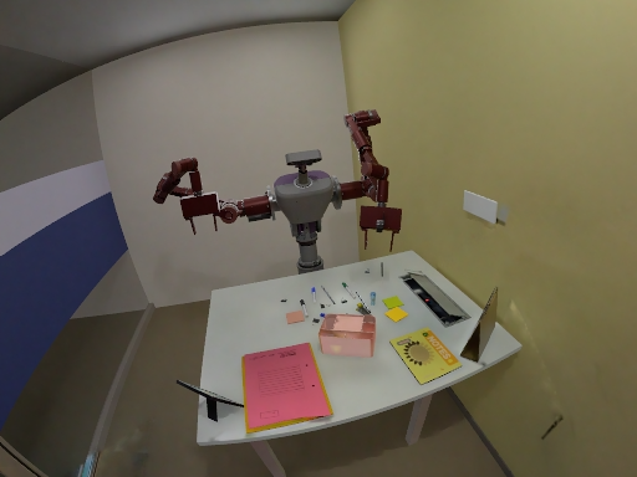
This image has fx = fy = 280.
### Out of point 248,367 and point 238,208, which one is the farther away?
point 238,208

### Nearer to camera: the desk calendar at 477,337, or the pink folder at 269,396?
the pink folder

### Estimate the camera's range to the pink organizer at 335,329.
~97.9 cm

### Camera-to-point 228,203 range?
~131.5 cm

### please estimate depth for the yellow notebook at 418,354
~91.2 cm

